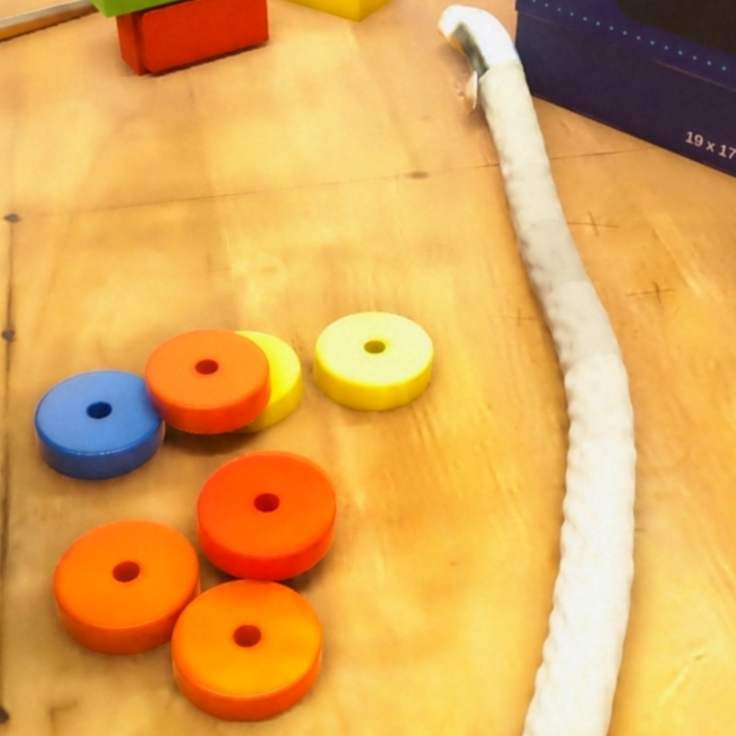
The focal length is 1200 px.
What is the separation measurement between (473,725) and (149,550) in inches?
3.70

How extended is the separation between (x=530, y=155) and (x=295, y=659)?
23.0cm

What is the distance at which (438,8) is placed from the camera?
57.0cm

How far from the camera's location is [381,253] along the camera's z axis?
42.4 cm

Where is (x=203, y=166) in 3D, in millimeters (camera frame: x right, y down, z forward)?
(-63, -77, 466)

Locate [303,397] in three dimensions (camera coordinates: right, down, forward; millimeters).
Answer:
(-20, 9, 368)

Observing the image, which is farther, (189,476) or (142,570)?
(189,476)

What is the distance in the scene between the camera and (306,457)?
34.8 centimetres

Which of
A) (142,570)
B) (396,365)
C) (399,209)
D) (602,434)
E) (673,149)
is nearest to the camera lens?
(142,570)

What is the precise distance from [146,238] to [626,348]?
0.566 ft

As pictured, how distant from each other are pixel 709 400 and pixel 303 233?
0.155m

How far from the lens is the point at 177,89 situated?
20.10 inches

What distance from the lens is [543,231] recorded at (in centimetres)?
40.8

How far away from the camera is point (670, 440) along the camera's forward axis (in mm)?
354

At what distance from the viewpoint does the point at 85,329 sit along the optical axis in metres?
0.391

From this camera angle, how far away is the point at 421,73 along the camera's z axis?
522 millimetres

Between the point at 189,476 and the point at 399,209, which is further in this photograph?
the point at 399,209
